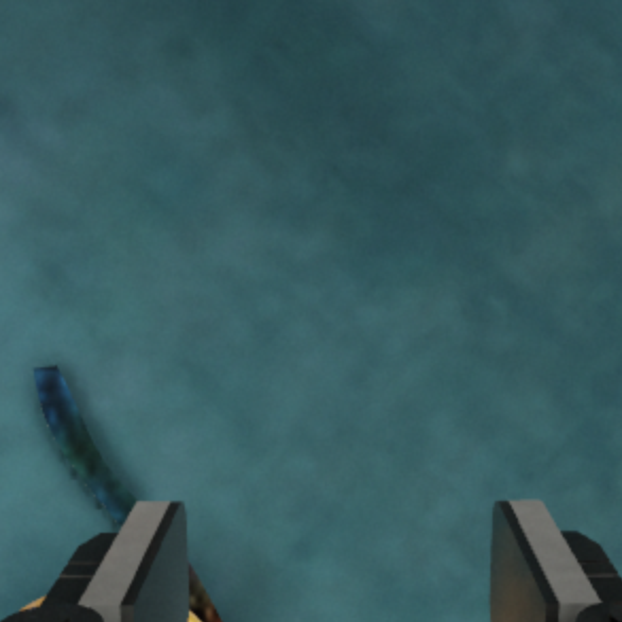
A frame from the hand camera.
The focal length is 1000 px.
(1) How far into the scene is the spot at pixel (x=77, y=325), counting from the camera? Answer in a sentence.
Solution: It's 0.260 metres away.
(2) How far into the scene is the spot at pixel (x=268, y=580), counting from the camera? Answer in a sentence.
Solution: It's 0.266 metres away.
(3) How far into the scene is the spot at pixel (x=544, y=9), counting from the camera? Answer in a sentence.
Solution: It's 0.308 metres away.
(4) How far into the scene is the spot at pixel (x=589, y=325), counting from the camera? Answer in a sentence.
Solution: It's 0.301 metres away.
